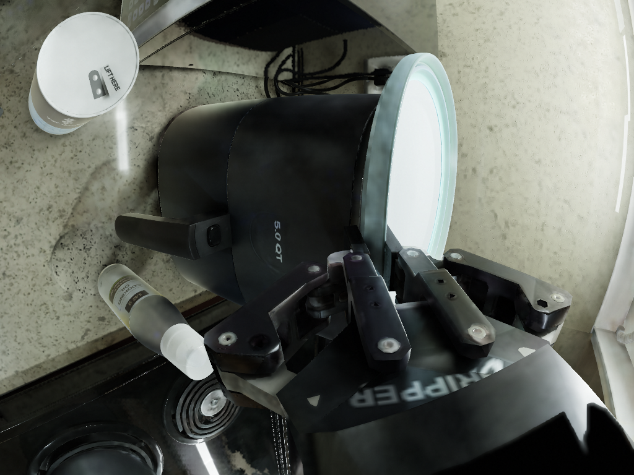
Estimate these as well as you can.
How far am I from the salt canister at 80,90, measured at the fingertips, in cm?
22.7 cm
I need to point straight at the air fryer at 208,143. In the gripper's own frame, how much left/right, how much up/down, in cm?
left: 12.8 cm, then up: 4.4 cm
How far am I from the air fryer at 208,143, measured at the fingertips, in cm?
20.1 cm
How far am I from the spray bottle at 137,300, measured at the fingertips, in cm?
22.4 cm
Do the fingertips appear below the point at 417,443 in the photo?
no
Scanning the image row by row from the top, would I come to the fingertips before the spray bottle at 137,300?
yes
